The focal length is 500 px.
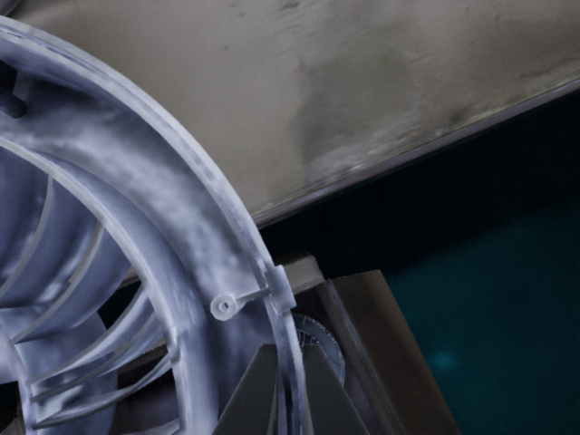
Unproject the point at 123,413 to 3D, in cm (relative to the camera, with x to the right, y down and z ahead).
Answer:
(-23.0, 27.1, 69.3)

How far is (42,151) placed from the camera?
0.119 m

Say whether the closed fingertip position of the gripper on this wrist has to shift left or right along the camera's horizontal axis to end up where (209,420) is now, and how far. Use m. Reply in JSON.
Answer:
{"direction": "left", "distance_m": 0.018}

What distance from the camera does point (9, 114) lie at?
0.384 ft

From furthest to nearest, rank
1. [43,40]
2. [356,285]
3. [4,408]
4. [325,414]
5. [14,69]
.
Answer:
1. [4,408]
2. [356,285]
3. [14,69]
4. [43,40]
5. [325,414]

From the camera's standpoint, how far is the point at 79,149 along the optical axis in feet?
0.392

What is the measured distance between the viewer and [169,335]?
0.087m

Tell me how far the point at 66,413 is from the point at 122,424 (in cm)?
66.3

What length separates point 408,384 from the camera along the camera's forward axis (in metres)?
0.532

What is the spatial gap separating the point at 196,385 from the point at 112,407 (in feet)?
0.137

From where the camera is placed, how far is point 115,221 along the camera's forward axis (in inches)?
3.62

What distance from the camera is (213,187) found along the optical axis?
0.295ft

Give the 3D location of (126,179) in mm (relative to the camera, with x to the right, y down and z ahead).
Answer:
(-39, -9, 119)

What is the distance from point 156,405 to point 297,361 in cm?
70.0

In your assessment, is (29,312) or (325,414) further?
(29,312)

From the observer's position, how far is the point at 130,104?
3.59 inches

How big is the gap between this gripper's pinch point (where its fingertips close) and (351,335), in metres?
0.388

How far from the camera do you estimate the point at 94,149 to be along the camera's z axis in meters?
0.120

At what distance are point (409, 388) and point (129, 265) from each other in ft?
1.583

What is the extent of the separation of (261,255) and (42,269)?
0.043 metres

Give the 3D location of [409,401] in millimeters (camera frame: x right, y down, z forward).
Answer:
(122, 188, 513)

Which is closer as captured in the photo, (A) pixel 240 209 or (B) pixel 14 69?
(A) pixel 240 209

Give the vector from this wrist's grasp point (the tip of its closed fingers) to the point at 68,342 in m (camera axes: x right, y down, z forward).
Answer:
(-0.047, -0.003, 0.007)

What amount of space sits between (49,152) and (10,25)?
0.113 ft

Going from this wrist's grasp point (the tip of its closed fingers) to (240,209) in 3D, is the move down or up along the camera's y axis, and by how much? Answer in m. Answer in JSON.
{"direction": "up", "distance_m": 0.031}

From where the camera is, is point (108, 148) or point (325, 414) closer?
point (325, 414)

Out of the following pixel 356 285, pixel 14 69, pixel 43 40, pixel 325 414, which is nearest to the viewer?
pixel 325 414
